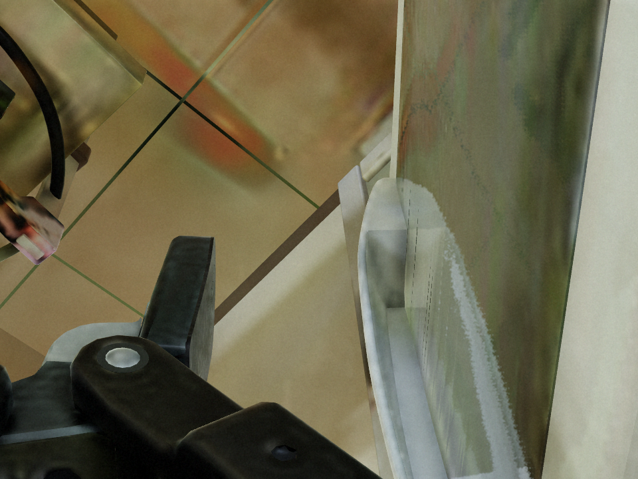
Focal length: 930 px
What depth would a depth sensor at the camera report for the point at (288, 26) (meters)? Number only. 1.37
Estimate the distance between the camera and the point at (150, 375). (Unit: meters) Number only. 0.11
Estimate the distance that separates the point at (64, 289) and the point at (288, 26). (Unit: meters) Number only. 0.59
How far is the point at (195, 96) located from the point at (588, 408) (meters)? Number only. 1.29
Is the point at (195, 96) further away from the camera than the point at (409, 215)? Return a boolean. True
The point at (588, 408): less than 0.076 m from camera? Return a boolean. False
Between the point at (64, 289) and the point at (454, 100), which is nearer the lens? point at (454, 100)
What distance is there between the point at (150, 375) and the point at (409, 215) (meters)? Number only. 0.26
